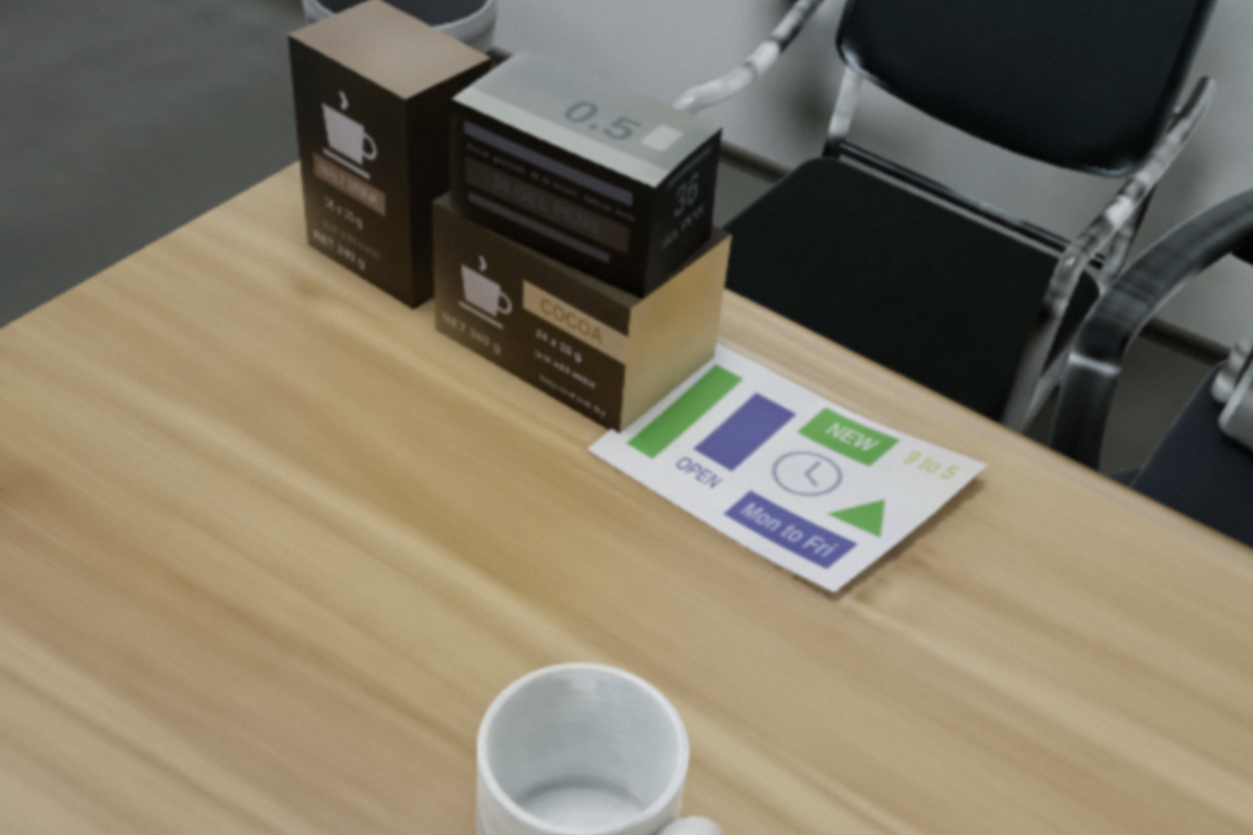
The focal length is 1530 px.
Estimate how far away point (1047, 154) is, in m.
1.777
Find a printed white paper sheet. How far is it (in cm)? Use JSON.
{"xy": [751, 437], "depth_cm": 93.8}
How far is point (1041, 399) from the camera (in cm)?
174.3
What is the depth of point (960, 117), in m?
1.816
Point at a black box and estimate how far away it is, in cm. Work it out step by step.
Position in the image: (612, 156)
Opposite edges: (450, 116), (712, 225)
Span in the image = sqrt((712 - 450)**2 + (225 - 116)**2) = 284 px
True span ~ 16.0 cm
Depth = focal length * true span / span in the image = 1530 * 16.0 / 284 = 86.2 cm
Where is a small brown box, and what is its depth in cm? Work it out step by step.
Position in the image: (474, 269)
Opposite edges: (435, 300), (716, 336)
Span in the image = sqrt((716 - 435)**2 + (336 - 300)**2) = 283 px
True span ~ 17.6 cm
Depth = focal length * true span / span in the image = 1530 * 17.6 / 283 = 95.2 cm
